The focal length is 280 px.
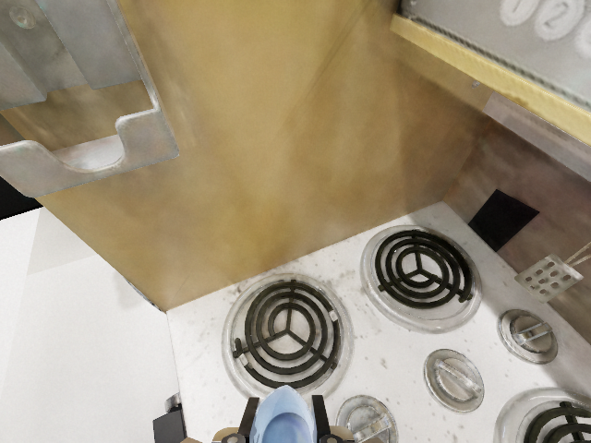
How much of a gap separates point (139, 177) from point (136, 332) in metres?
0.855

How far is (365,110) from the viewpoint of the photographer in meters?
0.214

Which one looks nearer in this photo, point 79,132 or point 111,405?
point 79,132

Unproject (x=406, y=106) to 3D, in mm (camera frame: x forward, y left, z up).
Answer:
(230, -91, 94)

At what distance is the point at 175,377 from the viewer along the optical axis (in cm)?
77.6

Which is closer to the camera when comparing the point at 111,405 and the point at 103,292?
the point at 111,405

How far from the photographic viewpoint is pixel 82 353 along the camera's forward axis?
816 mm

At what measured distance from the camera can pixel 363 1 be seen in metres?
0.155

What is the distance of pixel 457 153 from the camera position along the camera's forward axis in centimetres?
32.0

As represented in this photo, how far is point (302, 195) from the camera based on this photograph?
25.9 cm

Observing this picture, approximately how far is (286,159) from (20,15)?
0.495 ft

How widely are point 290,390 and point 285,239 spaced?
0.522 feet

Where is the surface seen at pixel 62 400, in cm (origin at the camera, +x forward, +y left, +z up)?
(74.8, 62.0, -47.5)

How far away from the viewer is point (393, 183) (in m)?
0.310

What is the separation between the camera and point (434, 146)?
289 millimetres

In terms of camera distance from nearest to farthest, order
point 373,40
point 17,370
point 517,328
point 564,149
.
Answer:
point 373,40 < point 564,149 < point 517,328 < point 17,370

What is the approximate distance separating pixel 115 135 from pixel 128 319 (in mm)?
906
